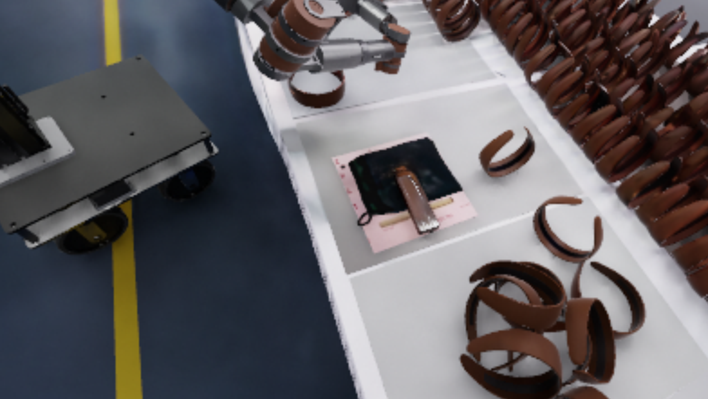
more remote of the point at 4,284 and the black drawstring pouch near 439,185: The point at 4,284
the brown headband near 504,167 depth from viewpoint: 0.84 metres
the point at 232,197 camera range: 1.66 metres
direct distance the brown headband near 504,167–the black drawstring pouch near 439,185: 0.16 metres
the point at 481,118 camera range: 0.93 metres
